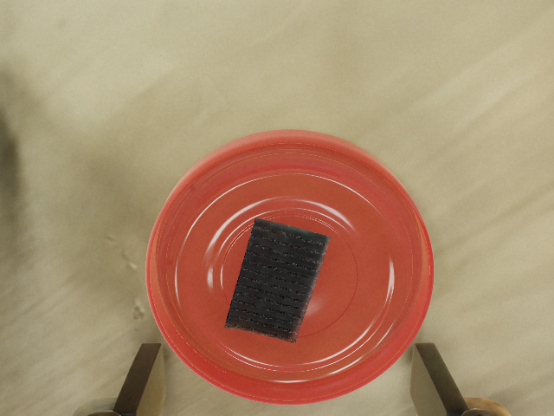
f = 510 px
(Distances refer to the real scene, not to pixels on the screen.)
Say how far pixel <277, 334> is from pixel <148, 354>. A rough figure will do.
4 centimeters

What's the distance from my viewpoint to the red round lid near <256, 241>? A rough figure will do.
16 centimeters

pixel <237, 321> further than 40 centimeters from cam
No

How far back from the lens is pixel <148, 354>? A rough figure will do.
17 centimeters

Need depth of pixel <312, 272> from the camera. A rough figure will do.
16 centimeters

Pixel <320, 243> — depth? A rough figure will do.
16 centimeters

